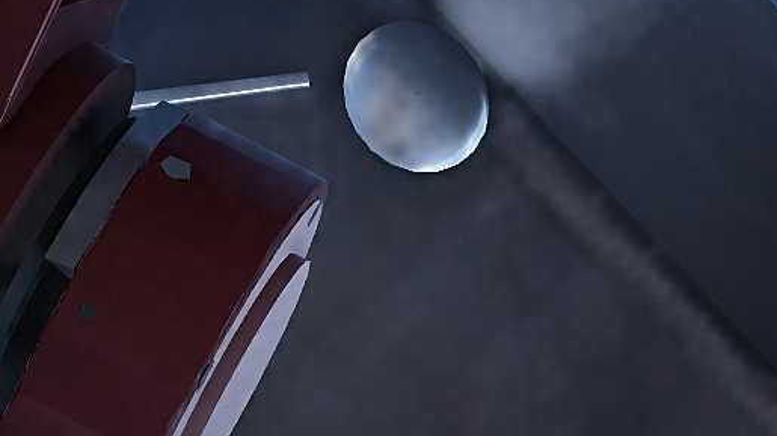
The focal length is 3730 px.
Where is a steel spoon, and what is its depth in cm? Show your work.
Pixel: (415, 89)
Endpoints: (360, 41), (472, 153)
Size in pixels = sqrt((472 - 360)^2 + (153 - 41)^2) = 158 px
Real size ≈ 2.9 cm
Depth = focal length * real size / size in pixels = 3730 * 2.9 / 158 = 68.5 cm
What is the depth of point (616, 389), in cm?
67.9
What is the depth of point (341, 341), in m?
0.676
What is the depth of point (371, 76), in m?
0.679
